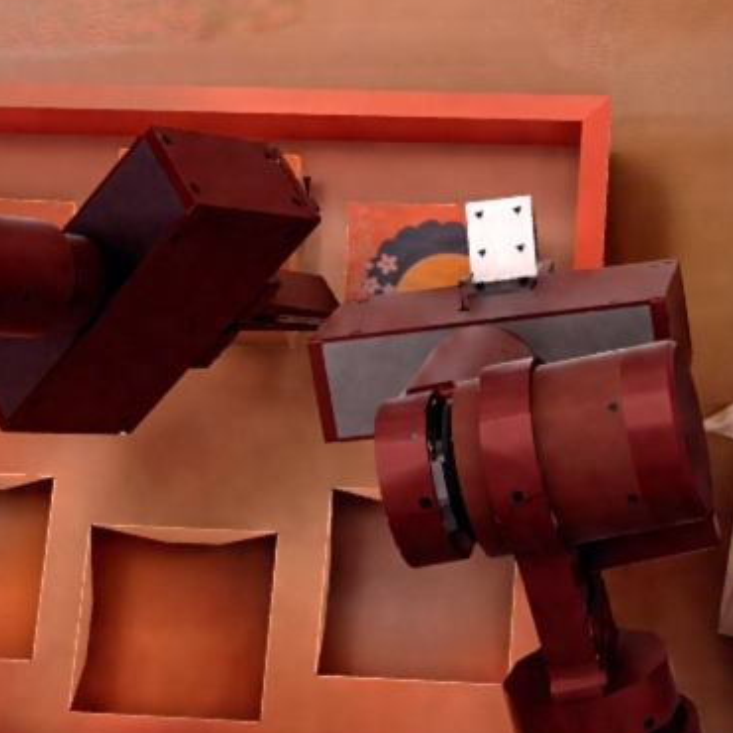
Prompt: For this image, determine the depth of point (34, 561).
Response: about 1.138 m

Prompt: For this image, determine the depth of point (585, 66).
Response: about 1.205 m

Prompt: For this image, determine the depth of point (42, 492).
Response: about 1.149 m

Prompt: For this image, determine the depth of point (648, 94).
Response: about 1.198 m

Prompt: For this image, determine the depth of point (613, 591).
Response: about 1.117 m

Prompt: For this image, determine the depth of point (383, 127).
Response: about 1.149 m

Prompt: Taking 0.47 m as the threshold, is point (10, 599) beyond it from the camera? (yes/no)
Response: yes

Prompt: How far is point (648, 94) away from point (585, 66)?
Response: about 0.034 m

